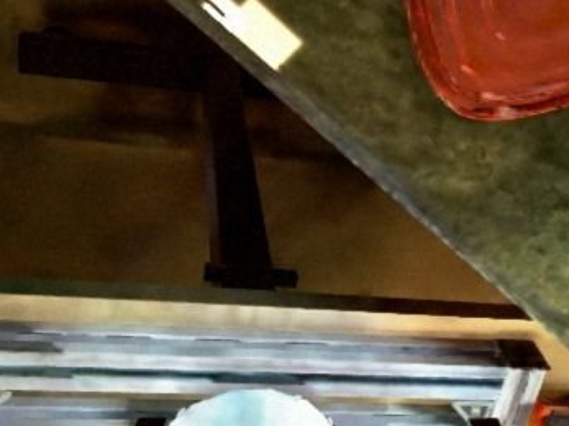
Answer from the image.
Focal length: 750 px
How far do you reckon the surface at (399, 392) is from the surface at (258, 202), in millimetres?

277 millimetres

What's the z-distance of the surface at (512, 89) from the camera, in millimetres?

416 millimetres

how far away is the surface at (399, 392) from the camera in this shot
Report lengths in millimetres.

635 millimetres

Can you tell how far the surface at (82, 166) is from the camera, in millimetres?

1415 millimetres

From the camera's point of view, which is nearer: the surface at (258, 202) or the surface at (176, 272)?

the surface at (258, 202)

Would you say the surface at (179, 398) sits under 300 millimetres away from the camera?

no

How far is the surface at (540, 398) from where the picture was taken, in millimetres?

677 millimetres

